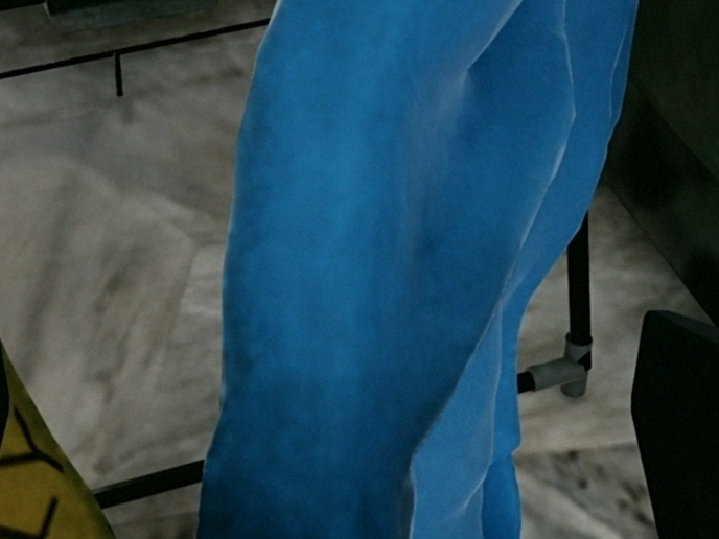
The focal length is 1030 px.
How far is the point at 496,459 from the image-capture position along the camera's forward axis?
525mm

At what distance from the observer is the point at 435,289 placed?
0.362 feet

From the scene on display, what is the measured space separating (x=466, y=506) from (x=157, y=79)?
1031mm

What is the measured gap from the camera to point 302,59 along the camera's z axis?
0.102 meters

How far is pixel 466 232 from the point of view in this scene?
125 millimetres

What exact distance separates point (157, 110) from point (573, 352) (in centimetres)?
62.7

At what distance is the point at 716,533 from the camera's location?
0.107 m

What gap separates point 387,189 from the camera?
0.101m

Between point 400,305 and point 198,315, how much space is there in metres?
0.974

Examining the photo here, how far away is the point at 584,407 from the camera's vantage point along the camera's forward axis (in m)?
0.987

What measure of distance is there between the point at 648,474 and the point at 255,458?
0.055 meters

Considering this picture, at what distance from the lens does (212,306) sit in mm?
1068

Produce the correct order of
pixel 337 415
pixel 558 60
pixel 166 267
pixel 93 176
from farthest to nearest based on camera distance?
pixel 93 176 → pixel 166 267 → pixel 558 60 → pixel 337 415

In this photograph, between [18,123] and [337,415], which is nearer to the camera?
[337,415]

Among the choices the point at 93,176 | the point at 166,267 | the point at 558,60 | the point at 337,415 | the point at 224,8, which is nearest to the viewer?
the point at 337,415

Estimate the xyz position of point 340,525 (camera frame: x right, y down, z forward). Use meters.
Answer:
(-0.002, 0.021, 0.086)

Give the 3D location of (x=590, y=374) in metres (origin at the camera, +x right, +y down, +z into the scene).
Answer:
(0.225, 0.102, 1.015)

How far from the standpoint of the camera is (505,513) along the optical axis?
54.9cm

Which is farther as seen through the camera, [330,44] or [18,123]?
[18,123]

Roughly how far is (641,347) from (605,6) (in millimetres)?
281

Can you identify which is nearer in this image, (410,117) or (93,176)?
(410,117)

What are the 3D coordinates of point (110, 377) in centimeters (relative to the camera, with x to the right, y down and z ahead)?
(-24.3, 10.5, 100.3)
